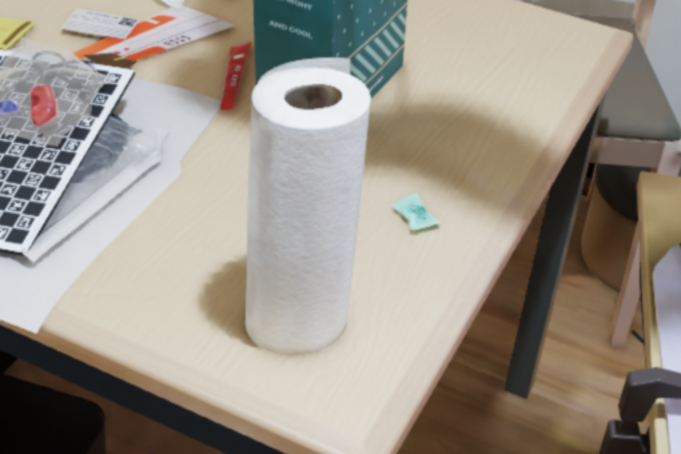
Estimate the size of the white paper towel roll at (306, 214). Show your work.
Physical size ≈ 29.4 cm
Edge pixels: (301, 354), (312, 59)
Size in pixels = √((312 - 301)² + (354 - 59)²) = 295 px
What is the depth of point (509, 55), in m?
1.588
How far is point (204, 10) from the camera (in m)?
1.629
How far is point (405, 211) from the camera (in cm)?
127.7
